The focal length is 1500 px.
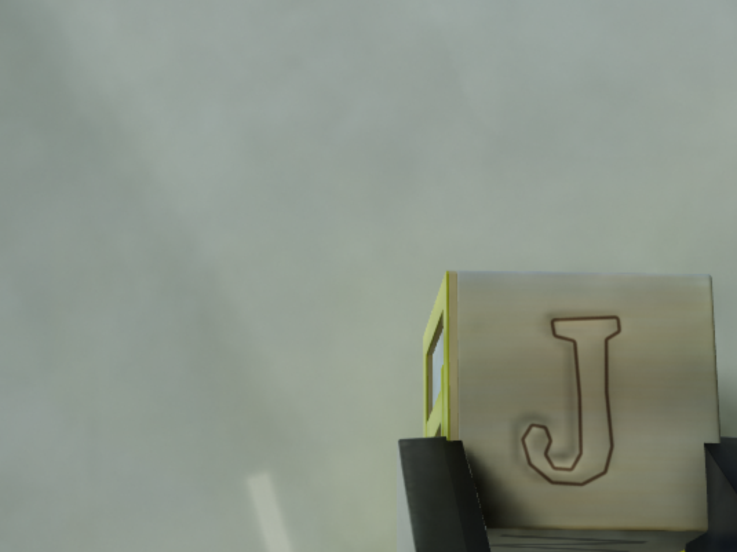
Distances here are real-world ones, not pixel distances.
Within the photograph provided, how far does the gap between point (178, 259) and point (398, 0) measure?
0.213ft

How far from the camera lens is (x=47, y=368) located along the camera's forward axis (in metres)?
0.27

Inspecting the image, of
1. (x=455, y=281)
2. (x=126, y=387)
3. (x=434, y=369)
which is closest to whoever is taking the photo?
(x=455, y=281)

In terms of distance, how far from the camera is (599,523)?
162 millimetres

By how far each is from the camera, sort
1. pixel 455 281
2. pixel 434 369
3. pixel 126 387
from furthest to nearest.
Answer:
1. pixel 126 387
2. pixel 434 369
3. pixel 455 281

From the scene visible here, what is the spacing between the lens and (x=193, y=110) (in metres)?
0.28

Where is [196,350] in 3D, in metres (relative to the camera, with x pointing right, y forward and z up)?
(-0.031, 0.269, -0.013)

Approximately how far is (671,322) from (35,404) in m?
0.14

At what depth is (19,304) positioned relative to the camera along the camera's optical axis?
271 mm

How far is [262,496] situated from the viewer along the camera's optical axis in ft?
0.87

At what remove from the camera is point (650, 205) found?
27.8 cm

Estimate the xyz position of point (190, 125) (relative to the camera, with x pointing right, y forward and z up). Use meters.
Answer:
(-0.033, 0.279, 0.028)

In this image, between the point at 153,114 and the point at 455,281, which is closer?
the point at 455,281

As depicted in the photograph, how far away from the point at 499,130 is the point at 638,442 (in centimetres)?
12.5

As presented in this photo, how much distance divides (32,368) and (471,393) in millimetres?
125

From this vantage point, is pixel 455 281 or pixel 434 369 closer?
pixel 455 281

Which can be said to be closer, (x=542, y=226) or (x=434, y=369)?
(x=434, y=369)

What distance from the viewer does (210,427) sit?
0.874 ft

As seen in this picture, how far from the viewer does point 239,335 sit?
0.27m

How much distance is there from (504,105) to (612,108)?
2.0 cm

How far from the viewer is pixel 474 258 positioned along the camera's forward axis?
0.28 m

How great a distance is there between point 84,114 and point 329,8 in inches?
1.99

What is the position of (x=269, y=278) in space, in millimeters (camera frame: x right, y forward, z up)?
(-18, 273, -1)
